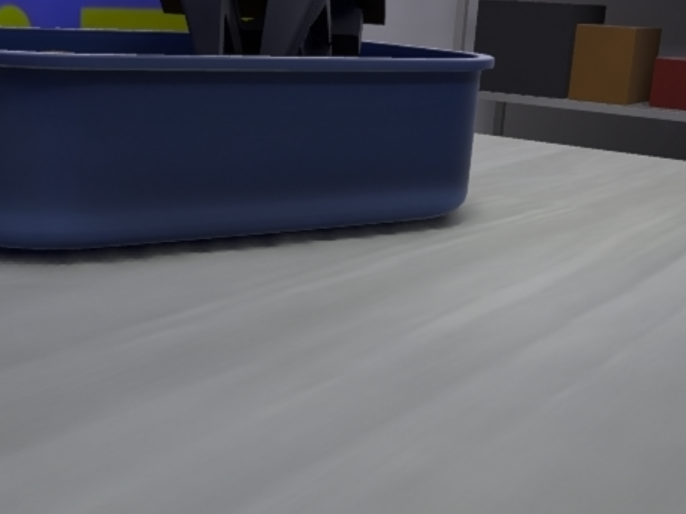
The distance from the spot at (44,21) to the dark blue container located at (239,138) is 32.2 cm.
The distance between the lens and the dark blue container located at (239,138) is 37.6 cm.
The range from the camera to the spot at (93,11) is 67.7 cm.
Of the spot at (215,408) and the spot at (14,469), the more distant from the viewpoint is the spot at (215,408).
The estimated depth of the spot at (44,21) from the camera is 64.3 cm.
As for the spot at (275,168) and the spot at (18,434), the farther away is the spot at (275,168).
